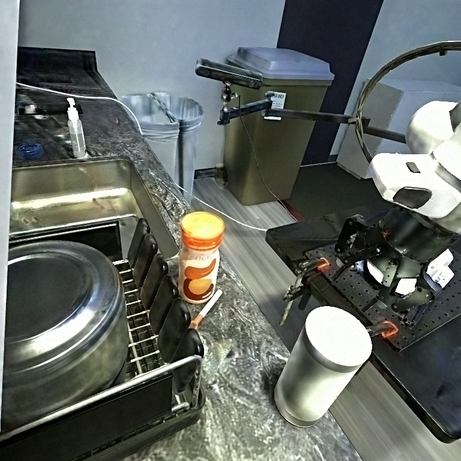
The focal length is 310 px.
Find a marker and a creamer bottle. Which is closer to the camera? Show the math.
Marker: pixel (217, 295), depth ≈ 59.6 cm
Creamer bottle: pixel (194, 277), depth ≈ 53.5 cm
Comparison: 53.5 < 59.6
Closer: creamer bottle
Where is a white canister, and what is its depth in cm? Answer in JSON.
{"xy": [320, 379], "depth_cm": 35.9}
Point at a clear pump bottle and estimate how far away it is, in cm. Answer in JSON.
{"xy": [78, 149], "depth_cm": 95.9}
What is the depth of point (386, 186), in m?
0.301
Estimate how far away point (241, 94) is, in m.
2.091
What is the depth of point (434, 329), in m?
0.674
